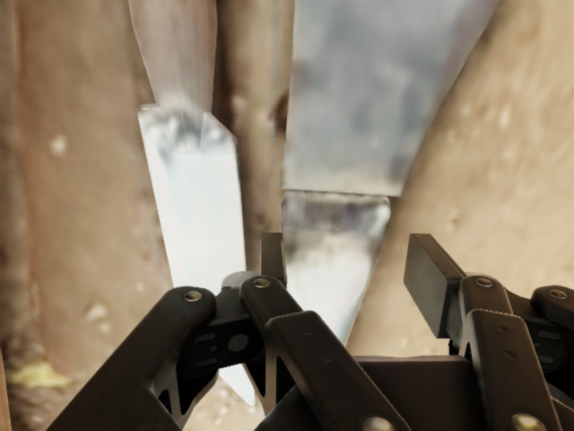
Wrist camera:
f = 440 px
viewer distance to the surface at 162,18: 5 inches
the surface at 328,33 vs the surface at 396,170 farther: the surface at 396,170
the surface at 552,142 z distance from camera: 7 inches
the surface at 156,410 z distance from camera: 3 inches
